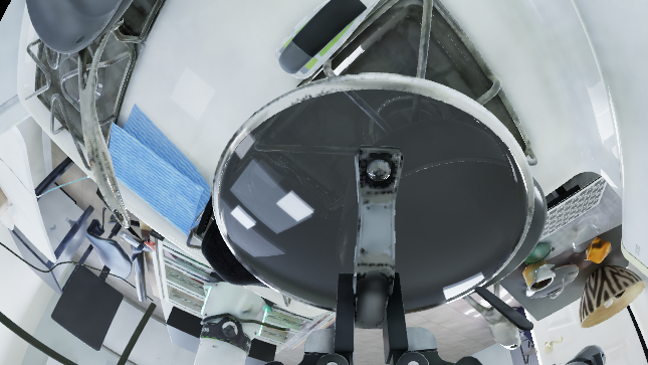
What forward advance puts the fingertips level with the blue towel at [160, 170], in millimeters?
176 millimeters.
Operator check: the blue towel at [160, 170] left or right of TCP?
Left.
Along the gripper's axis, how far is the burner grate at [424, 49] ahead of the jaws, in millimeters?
138 millimeters.
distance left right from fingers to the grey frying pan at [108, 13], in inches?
9.2 inches left.
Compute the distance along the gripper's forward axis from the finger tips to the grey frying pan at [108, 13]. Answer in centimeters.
13.9 centimeters.
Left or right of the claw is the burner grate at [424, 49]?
Right.
